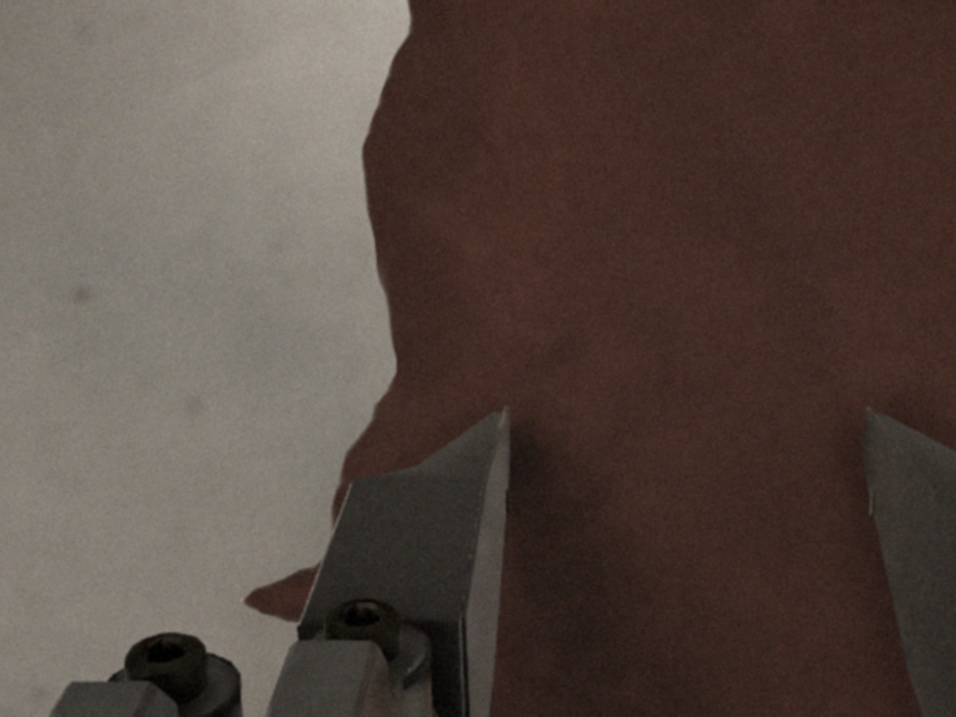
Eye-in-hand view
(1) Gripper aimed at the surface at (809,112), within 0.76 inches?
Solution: No
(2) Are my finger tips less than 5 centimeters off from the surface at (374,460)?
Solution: Yes
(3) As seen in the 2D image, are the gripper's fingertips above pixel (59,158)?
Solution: No.
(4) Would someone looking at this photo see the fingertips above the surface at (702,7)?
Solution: No.
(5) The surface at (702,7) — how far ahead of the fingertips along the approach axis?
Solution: Roughly 2 centimeters.
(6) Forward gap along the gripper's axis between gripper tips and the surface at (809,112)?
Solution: 2 centimeters more.
